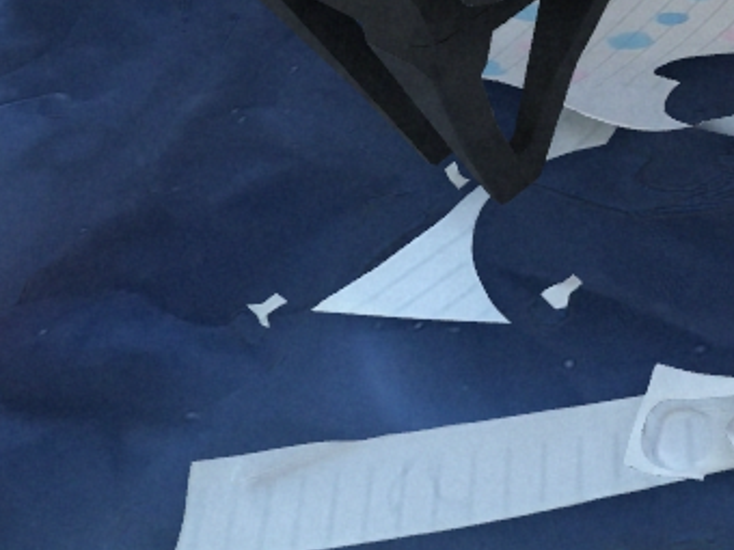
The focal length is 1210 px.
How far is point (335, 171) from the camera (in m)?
0.348
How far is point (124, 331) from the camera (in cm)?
32.4
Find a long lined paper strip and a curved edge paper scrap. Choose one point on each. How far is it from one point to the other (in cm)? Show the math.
Long lined paper strip: at (529, 473), depth ~ 26.0 cm
Curved edge paper scrap: at (428, 259), depth ~ 31.2 cm
Gap in the image plane ~ 4.9 cm
Depth gap = 31.2 - 26.0 = 5.2 cm
Straight-line distance = sqrt(gap in the image plane**2 + depth gap**2) = sqrt(4.9**2 + 5.2**2) = 7.1 cm
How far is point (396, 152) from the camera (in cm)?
34.8
